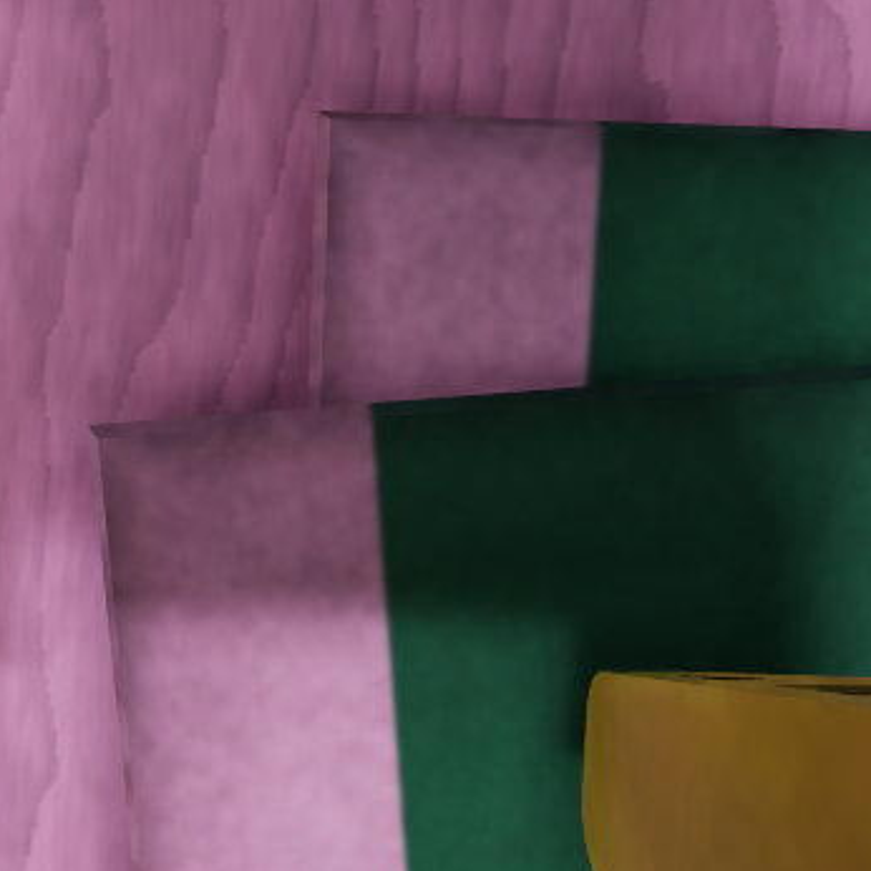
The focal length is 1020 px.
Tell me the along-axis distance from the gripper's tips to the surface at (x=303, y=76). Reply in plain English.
Looking down the gripper's axis, the fingertips are behind the surface at (x=303, y=76) by 2.4 centimeters.

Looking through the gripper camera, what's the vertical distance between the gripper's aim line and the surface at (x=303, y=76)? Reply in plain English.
In the eye-in-hand camera, the up/down gap between the gripper's aim and the surface at (x=303, y=76) is 5.3 centimeters up.

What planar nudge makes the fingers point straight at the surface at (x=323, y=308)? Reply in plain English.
Lining up the fingers on the surface at (x=323, y=308) means moving them 0.4 centimeters right and 3.3 centimeters up.

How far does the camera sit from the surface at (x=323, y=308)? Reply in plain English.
The scene depth at the surface at (x=323, y=308) is 8.9 centimeters.

